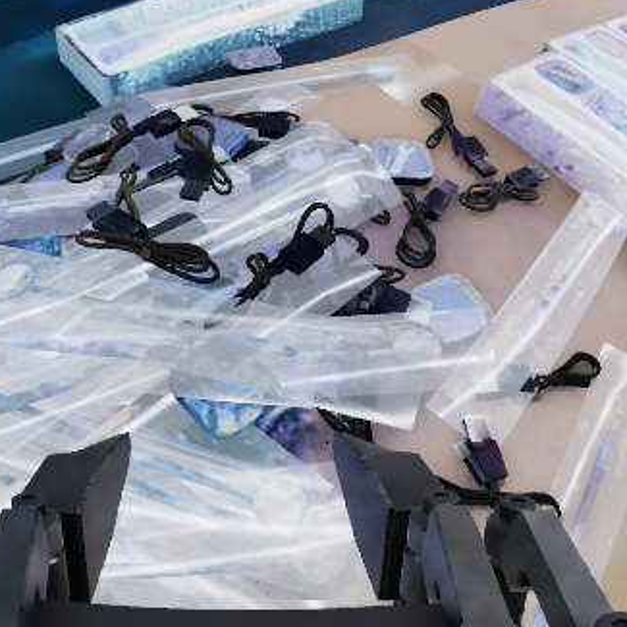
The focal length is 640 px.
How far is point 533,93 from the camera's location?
1.529ft

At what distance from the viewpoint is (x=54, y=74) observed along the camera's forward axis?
0.48m

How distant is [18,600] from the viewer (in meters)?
0.06

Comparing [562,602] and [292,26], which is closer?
[562,602]

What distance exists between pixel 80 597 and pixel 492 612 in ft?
0.25

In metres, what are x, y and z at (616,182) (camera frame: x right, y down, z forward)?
(0.207, -0.086, 0.397)

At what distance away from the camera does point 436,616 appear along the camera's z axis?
2.99 inches

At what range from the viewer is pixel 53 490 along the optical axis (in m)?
0.11

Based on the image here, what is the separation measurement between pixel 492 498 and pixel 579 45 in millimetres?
429

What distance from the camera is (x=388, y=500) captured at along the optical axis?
0.11 metres

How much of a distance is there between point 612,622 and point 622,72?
554 millimetres

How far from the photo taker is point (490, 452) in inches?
11.54

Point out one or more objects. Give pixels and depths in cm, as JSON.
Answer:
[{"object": "long translucent plastic sachet", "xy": [537, 330], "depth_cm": 33.8}, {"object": "long clear plastic sachet", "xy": [595, 517], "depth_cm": 27.5}]

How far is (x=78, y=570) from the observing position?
104 millimetres

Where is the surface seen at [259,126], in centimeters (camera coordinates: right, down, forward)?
(-3.4, -12.3, 40.7)
